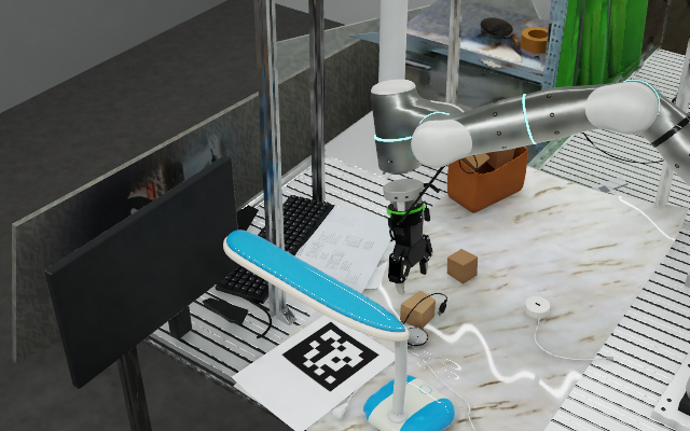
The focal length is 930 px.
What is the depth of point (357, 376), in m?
2.054
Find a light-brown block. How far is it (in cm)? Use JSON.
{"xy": [460, 270], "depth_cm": 229.6}
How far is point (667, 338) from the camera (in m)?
2.161
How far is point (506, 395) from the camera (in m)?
2.013
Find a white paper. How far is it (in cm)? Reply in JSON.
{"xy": [330, 352], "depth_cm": 211.8}
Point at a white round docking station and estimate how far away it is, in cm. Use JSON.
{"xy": [532, 308], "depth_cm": 220.7}
